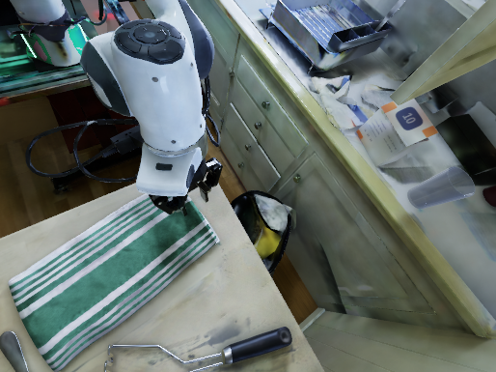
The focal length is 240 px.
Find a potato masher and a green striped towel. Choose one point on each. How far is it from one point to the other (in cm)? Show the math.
Potato masher: pixel (265, 338), depth ≈ 44.0 cm
Green striped towel: pixel (153, 247), depth ≈ 48.3 cm
Offset in the image plane ≈ 26.4 cm
Depth offset = 48.3 − 44.0 = 4.3 cm
Total distance = √(offset in the image plane² + depth offset²) = √(26.4² + 4.3²) = 26.7 cm
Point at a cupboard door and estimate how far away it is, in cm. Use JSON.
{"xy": [420, 303], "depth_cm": 70.7}
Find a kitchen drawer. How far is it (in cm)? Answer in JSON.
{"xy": [273, 105], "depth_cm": 93.6}
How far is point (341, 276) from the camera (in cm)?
100.9
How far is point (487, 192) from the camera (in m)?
0.772
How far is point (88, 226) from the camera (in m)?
0.479
